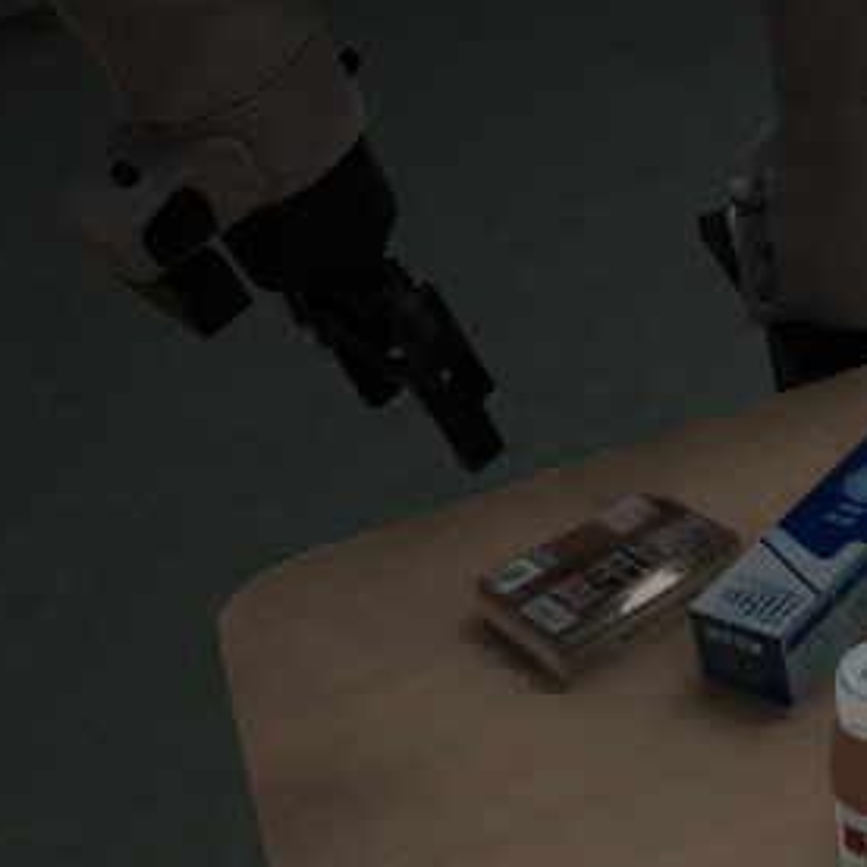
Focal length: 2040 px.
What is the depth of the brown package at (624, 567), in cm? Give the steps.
True span ≈ 11.8 cm
Edge pixels: (512, 639), (706, 517)
Apparent span = √((706 − 512)² + (639 − 517)²) = 229 px
Distance = focal length × true span / apparent span = 2040 × 11.8 / 229 = 105.1 cm
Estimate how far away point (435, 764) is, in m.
0.974
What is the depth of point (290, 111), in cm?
81.5
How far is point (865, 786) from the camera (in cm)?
78.7
